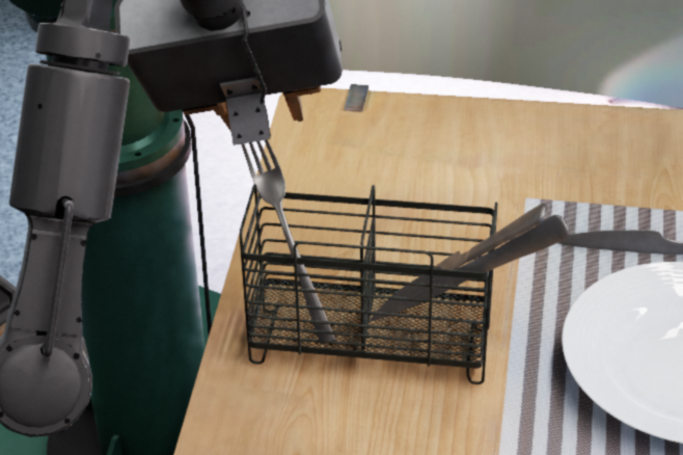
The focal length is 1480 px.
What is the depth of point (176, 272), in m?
1.465
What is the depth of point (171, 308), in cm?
148.5
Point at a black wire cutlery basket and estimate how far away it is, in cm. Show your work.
Location: (365, 264)
Edge pixels: (241, 268), (492, 290)
Size in the image = √((492 - 241)² + (290 - 268)²) = 252 px
Actual size ≈ 20.3 cm
Distance from the camera = focal length × actual size / size in the image = 1480 × 20.3 / 252 = 119.2 cm
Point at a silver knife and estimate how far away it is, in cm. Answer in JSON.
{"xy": [631, 245], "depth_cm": 133.4}
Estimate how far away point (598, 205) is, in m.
1.390
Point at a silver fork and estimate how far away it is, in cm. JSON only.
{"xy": [265, 182], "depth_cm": 121.7}
